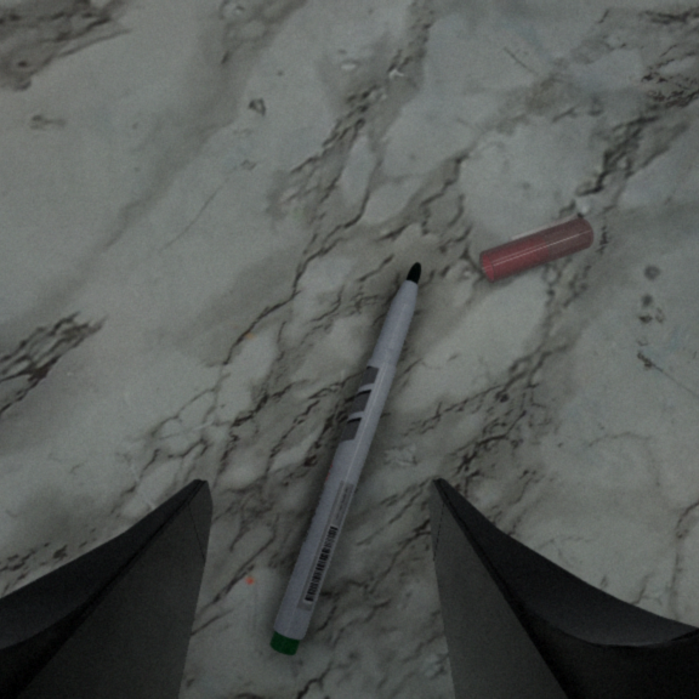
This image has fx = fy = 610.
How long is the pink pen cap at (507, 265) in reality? approximately 4 cm
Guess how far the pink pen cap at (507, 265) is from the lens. approximately 22 cm
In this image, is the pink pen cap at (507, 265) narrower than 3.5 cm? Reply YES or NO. YES
